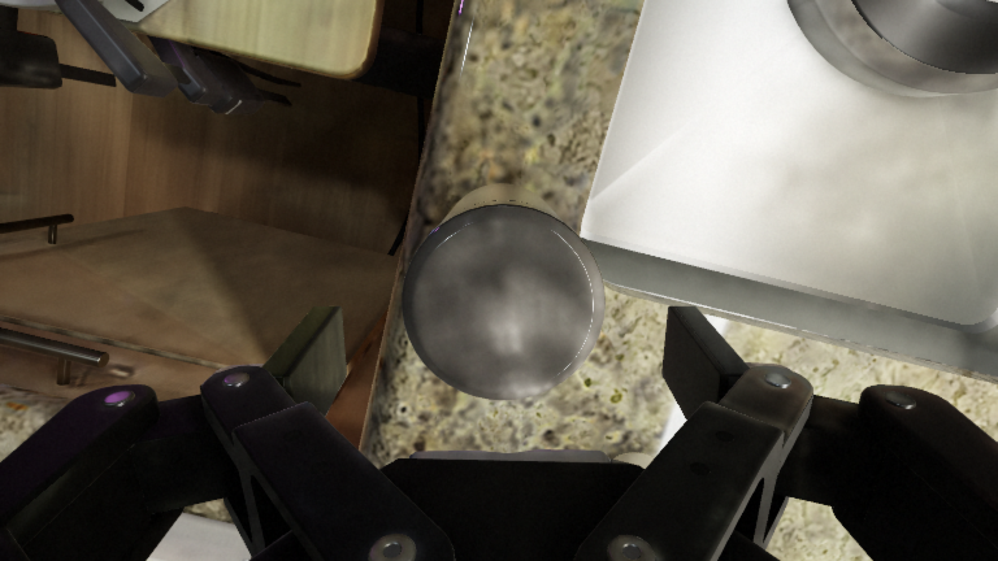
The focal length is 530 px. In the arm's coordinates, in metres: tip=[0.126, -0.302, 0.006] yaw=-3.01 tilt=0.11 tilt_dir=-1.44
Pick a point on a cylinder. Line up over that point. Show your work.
Cylinder: pixel (481, 334)
Going straight down, the gripper lands at: (502, 307)
Offset right in the image ≈ -0.007 m
Offset up in the image ≈ -0.009 m
Image right, in the arm's axes = (cos(yaw), sin(yaw)) = (cos(-3.01), sin(-3.01)) = (-0.991, -0.131)
Image up, in the arm's axes = (-sin(yaw), cos(yaw)) = (0.131, -0.991)
Move = offset right × image right + offset up × image up = -0.007 × (-0.991, -0.131) + (-0.009) × (0.131, -0.991) = (0.006, 0.010) m
Goal = tip + move = (0.126, -0.302) + (0.006, 0.010) = (0.132, -0.292) m
Distance to move = √(0.006² + 0.010²) = 0.012 m
Lined up to begin with (within 0.02 m)? 0.012 < 0.02, so yes
